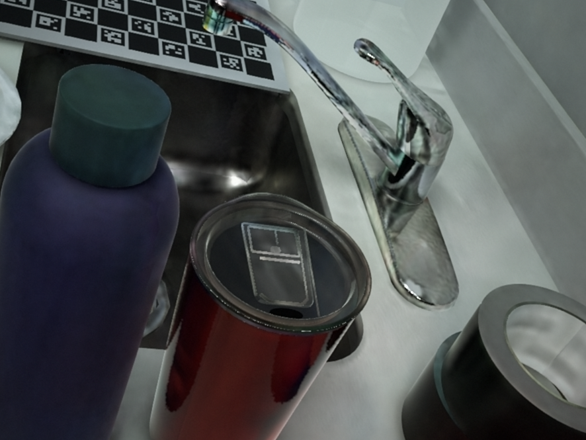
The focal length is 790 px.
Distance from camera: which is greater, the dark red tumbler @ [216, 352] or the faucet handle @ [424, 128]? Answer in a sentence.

The faucet handle is more distant.

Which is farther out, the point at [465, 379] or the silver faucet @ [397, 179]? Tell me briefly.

Probably the silver faucet @ [397, 179].

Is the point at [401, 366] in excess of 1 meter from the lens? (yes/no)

no

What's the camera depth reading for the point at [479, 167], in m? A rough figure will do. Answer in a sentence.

It's 0.81 meters away.

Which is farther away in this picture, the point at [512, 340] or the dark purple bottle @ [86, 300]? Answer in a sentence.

I'd go with the point at [512, 340].

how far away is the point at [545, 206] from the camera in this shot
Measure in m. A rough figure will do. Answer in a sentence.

The point at [545, 206] sits about 0.73 meters away.

